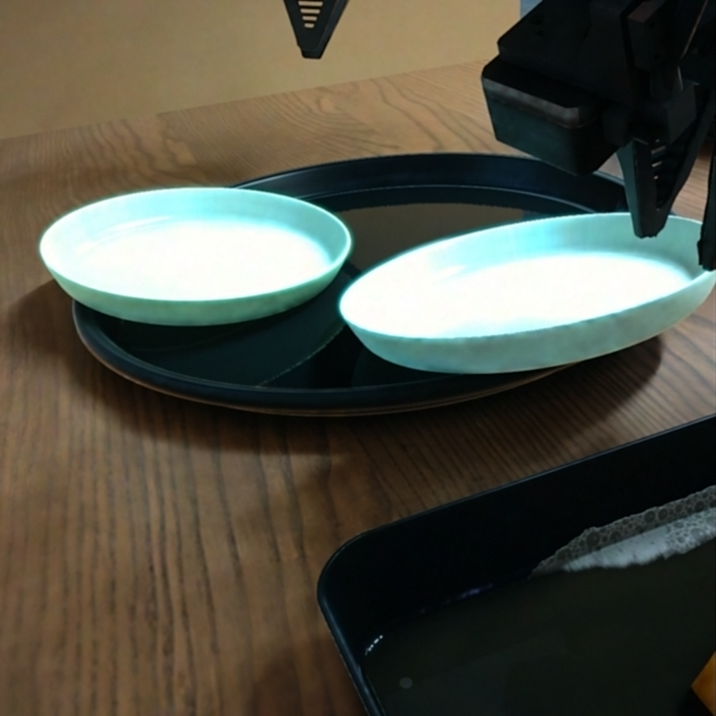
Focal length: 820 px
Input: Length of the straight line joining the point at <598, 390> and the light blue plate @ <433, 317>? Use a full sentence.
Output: The real-world distance between the point at <598, 390> and the light blue plate @ <433, 317> is approximately 3.7 in.
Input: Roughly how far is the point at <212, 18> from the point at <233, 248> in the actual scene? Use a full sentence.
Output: The 3D distance between the point at <212, 18> and the point at <233, 248> comes to 22.1 in.
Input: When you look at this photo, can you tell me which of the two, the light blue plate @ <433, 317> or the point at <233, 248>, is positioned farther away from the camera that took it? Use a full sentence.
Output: As for the light blue plate @ <433, 317> and the point at <233, 248>, the farther away is the point at <233, 248>.
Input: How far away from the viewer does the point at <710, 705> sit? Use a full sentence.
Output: The camera depth at the point at <710, 705> is 8.6 in.
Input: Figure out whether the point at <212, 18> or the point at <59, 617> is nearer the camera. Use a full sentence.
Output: Between the point at <212, 18> and the point at <59, 617>, the nearer to the camera turns out to be the point at <59, 617>.
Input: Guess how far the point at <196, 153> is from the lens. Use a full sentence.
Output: The point at <196, 153> appears at a camera distance of 32.5 in.
